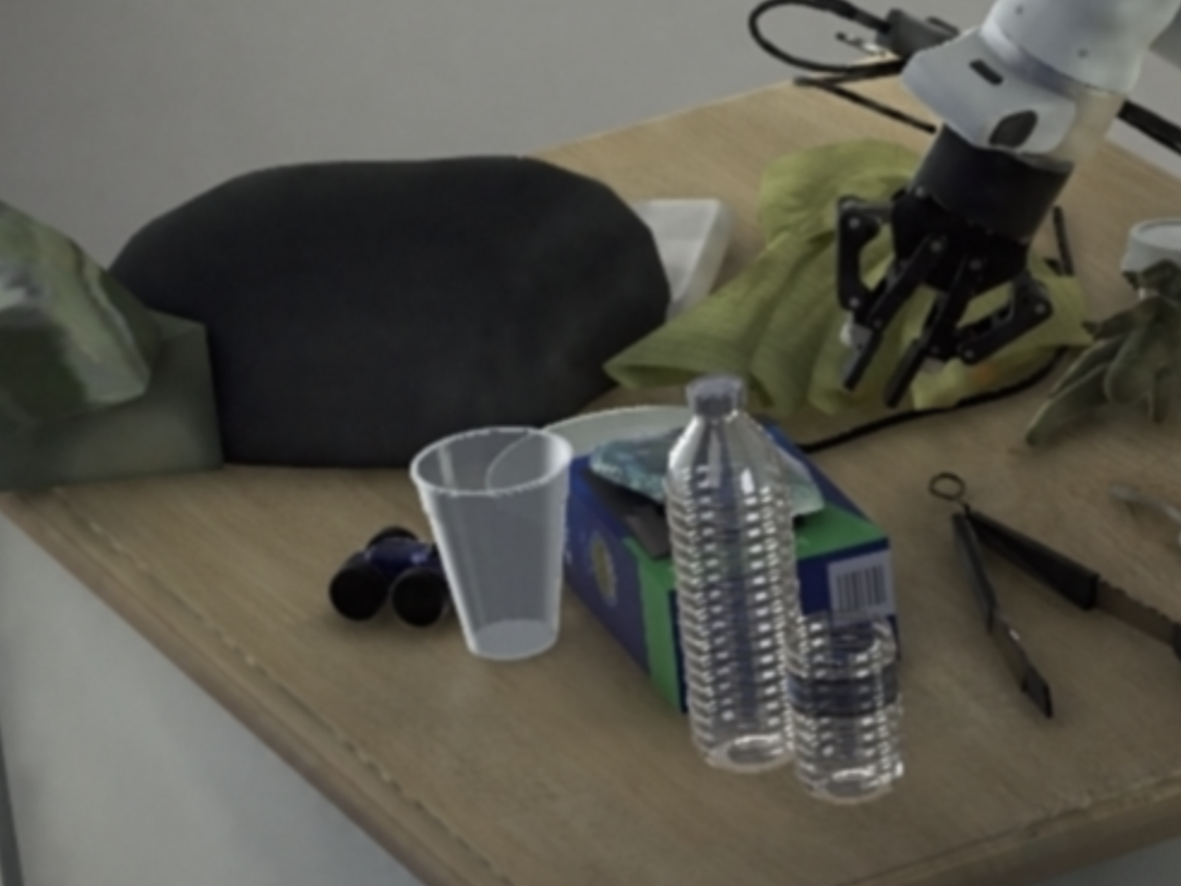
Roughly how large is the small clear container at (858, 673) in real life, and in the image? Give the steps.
True span: about 10.1 cm
Edge pixels: (835, 610), (854, 803)
Span in pixels = sqrt((854 - 835)^2 + (803 - 610)^2) = 194 px
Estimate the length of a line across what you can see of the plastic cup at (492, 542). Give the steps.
True span: about 12.8 cm
Edge pixels: (492, 427), (492, 659)
Span in pixels = 659 - 427 = 232 px
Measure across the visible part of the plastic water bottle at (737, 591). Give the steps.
True span: about 19.5 cm
Edge pixels: (718, 415), (757, 772)
Span in pixels = sqrt((757 - 718)^2 + (772 - 415)^2) = 359 px
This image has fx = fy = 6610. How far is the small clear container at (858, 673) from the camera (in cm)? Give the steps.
Depth = focal length * true span / span in pixels = 6610 * 10.1 / 194 = 344.1 cm
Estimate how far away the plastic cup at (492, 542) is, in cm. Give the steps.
Depth = focal length * true span / span in pixels = 6610 * 12.8 / 232 = 364.7 cm
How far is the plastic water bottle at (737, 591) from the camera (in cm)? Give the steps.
Depth = focal length * true span / span in pixels = 6610 * 19.5 / 359 = 359.0 cm
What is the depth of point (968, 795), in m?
3.40
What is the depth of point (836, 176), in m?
4.05
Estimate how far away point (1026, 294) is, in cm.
366.0
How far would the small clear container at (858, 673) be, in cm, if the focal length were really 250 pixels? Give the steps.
Depth = focal length * true span / span in pixels = 250 * 10.1 / 194 = 13.0 cm
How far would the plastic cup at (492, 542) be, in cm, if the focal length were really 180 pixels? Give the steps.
Depth = focal length * true span / span in pixels = 180 * 12.8 / 232 = 9.9 cm
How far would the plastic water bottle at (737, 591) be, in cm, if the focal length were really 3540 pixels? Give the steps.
Depth = focal length * true span / span in pixels = 3540 * 19.5 / 359 = 192.3 cm
